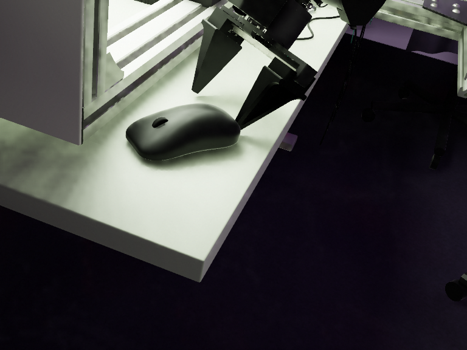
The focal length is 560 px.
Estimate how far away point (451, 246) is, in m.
1.761
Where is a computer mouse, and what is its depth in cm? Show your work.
Location: (167, 135)
Edges: (129, 142), (234, 119)
Apparent span = √((234 - 129)² + (142 - 119)²) = 107 px
Actual span ≈ 11.2 cm
Distance = focal length · actual span / apparent span = 560 · 11.2 / 107 = 58.6 cm
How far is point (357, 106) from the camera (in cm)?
247.3
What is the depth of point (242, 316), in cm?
138.3
